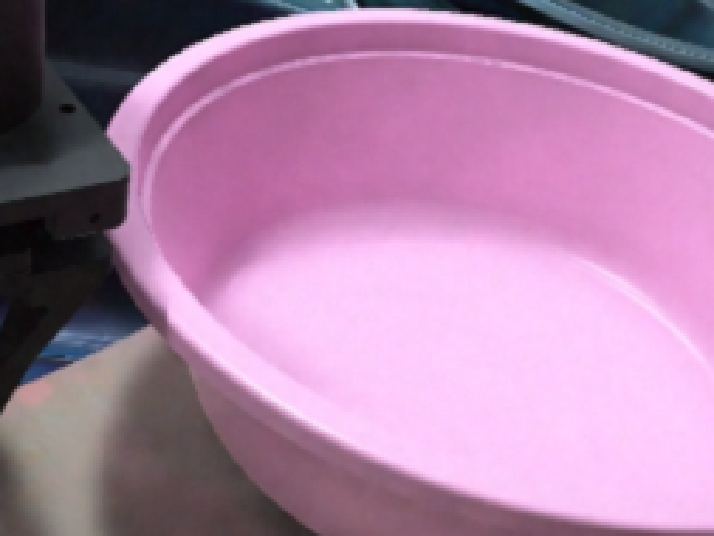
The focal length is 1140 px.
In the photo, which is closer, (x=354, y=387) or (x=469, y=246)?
(x=354, y=387)

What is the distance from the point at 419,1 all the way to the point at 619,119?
253 millimetres

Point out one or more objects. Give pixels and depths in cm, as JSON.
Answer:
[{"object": "pink plastic basin", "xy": [627, 365], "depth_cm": 40.0}]

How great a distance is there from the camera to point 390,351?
38.3 centimetres

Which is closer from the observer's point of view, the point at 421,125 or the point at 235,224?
the point at 235,224

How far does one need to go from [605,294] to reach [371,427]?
0.683 ft

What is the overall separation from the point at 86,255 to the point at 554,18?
404 mm

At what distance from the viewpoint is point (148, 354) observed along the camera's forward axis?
1.232 ft

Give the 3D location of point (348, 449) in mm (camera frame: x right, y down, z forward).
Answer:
(-2, 38, 241)

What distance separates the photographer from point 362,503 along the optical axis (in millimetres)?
280

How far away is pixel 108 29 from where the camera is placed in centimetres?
63.0

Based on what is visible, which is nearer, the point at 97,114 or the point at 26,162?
the point at 26,162

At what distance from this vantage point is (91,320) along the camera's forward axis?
686 mm

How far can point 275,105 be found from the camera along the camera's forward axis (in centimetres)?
40.2

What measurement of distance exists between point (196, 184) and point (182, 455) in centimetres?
8.9

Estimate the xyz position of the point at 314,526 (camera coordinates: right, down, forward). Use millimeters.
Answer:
(-11, 69, 304)

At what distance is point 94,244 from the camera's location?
269 mm

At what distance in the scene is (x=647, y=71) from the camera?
423 millimetres
